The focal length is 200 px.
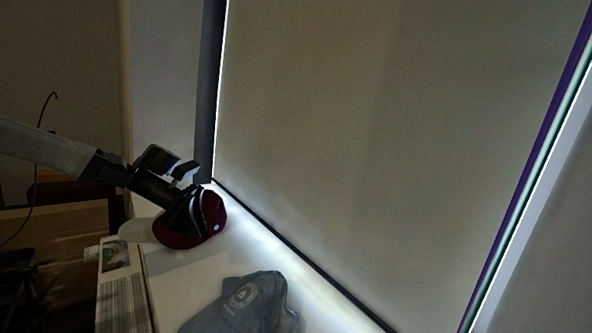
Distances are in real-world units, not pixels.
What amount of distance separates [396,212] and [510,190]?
0.180 m

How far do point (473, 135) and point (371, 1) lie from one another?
37.6cm

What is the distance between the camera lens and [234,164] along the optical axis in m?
0.987

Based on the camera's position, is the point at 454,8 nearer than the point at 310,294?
Yes

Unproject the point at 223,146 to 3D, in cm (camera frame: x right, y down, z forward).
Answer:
(-39.6, -11.2, 107.6)

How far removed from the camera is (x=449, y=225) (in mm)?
361

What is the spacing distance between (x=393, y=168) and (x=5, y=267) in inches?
40.95

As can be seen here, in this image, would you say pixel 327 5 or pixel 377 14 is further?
pixel 327 5

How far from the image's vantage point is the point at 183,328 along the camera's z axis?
1.290 feet

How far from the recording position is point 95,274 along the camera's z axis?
1158 millimetres

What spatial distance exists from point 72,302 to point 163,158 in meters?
1.408

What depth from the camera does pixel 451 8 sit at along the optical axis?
353 millimetres

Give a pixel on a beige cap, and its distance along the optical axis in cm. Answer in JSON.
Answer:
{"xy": [138, 231], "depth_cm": 66.7}

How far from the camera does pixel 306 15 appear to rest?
611 millimetres

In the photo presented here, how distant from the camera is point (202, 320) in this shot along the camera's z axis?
0.406m

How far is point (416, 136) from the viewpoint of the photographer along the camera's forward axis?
397 millimetres

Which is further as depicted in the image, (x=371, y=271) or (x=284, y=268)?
(x=284, y=268)

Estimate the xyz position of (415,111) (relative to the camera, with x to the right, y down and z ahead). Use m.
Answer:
(0.243, -0.112, 0.397)
